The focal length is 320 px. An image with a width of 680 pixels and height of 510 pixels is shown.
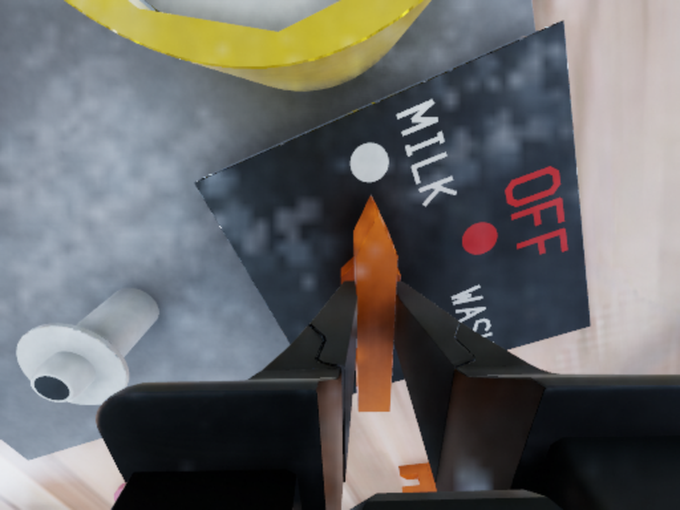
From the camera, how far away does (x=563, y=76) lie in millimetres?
96

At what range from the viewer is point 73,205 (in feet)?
0.448

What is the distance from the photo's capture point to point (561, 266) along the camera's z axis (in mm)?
123

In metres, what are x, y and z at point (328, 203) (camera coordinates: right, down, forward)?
(-0.004, -0.018, 0.113)

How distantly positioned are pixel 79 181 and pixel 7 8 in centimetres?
5.9

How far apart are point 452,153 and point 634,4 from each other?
0.094 metres

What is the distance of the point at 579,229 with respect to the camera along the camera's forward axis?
0.383 ft

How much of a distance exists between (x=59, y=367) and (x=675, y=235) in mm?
273

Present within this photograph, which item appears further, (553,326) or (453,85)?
(553,326)

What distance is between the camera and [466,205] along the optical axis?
0.113 m

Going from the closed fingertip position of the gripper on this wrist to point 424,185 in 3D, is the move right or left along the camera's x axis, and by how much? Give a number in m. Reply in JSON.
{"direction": "right", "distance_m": 0.018}

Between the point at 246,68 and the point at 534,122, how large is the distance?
9.3 centimetres

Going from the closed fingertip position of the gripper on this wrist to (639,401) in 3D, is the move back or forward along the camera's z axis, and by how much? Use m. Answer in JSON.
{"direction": "back", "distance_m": 0.076}

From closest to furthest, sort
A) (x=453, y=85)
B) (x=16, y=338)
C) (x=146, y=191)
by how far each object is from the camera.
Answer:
1. (x=453, y=85)
2. (x=146, y=191)
3. (x=16, y=338)

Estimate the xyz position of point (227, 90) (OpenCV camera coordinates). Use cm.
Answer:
(-4.2, -6.1, 11.8)

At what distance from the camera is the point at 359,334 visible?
0.337 ft

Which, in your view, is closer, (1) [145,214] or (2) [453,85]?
(2) [453,85]

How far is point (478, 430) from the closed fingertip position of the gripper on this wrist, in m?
0.063

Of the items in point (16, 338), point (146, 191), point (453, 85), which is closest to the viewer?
point (453, 85)

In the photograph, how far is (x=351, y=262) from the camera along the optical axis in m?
0.119

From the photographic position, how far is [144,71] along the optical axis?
0.115 metres

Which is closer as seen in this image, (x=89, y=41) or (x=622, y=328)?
(x=89, y=41)

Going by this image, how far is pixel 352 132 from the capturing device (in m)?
0.103

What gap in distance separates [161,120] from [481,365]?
135mm

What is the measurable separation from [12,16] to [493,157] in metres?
0.171

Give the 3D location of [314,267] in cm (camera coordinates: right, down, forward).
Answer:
(-1.0, 0.5, 12.4)

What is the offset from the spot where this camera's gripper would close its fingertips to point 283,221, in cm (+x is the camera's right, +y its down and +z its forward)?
(-3.2, -2.7, 0.2)
